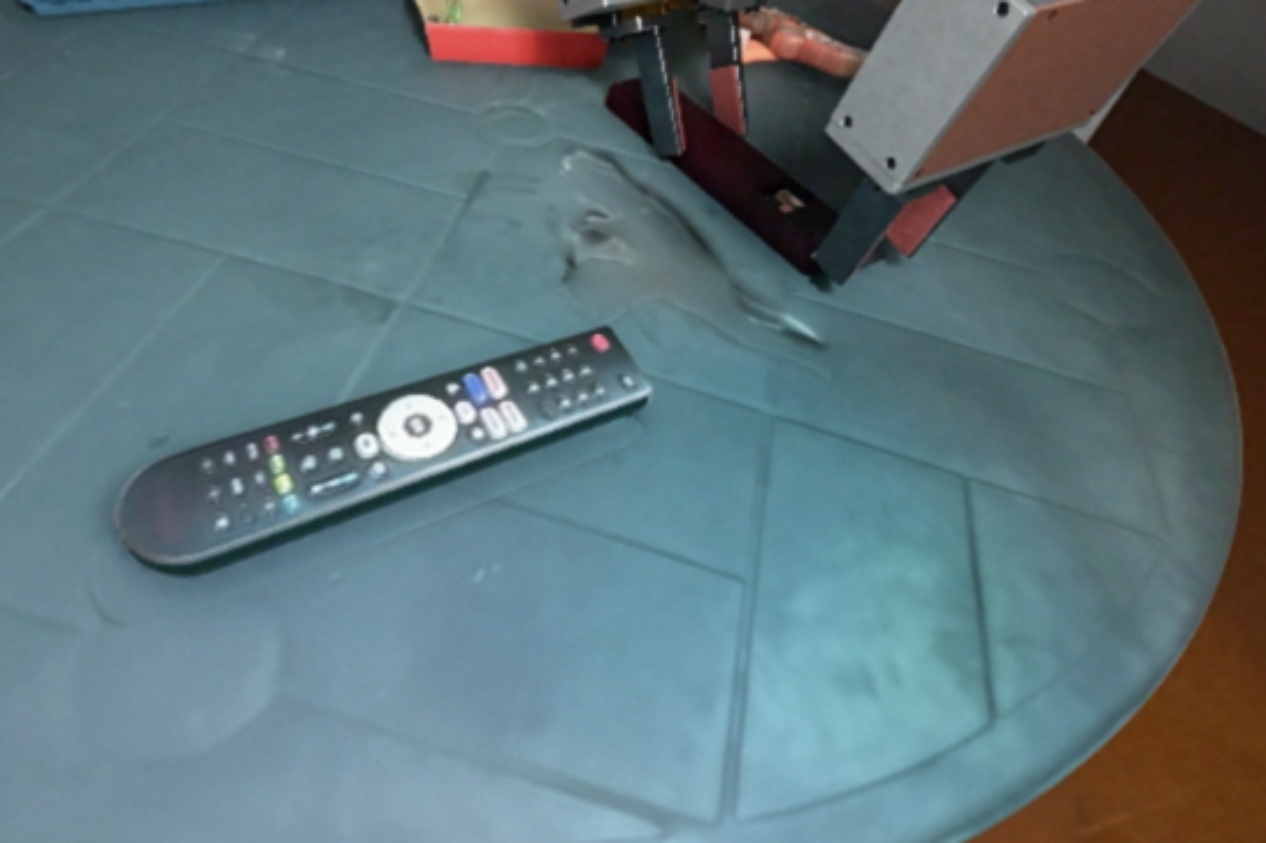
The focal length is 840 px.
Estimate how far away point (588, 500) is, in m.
0.35
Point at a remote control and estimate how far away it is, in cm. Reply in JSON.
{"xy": [205, 535], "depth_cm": 29.3}
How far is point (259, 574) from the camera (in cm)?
30.9
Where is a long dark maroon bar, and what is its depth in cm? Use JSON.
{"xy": [705, 161], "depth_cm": 50.8}
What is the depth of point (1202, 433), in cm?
43.0
